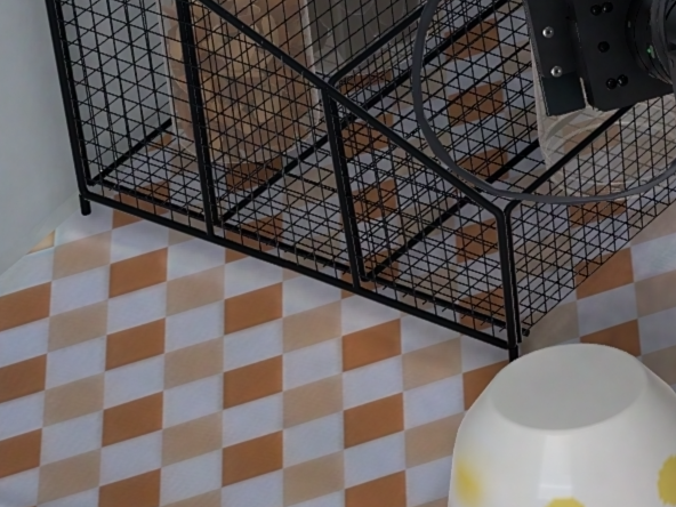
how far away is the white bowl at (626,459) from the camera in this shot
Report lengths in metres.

2.60m

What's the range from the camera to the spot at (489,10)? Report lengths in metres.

3.02m

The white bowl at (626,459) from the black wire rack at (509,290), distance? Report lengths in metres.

0.16m

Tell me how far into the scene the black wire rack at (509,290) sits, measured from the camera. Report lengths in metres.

2.74m

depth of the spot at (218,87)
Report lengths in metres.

2.80m

